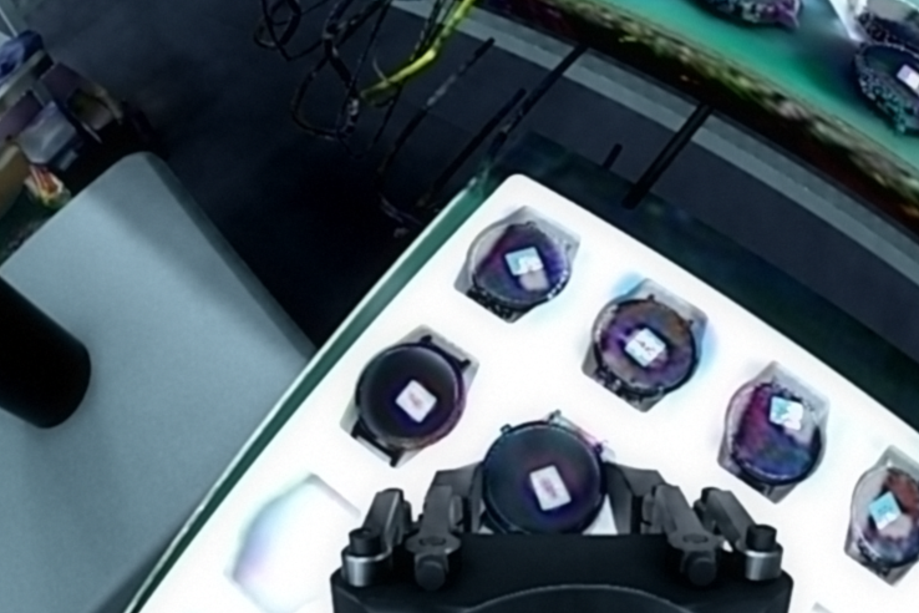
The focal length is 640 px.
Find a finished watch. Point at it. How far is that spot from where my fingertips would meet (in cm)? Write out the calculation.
Where the fingertips would meet: at (543, 469), depth ≈ 23.4 cm
Finished watch: at (630, 364), depth ≈ 26.1 cm
Forward = object depth − fingertip depth = 26.1 − 23.4 = 2.7 cm
Right of the fingertips ≈ 3.7 cm
Down from the fingertips ≈ -4.0 cm
Total distance = √(forward² + right² + down²) = √(2.7² + 3.7² + (-4.0)²) = 6.1 cm
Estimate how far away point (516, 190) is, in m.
0.290
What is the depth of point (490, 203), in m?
0.287
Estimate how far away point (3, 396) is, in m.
0.550
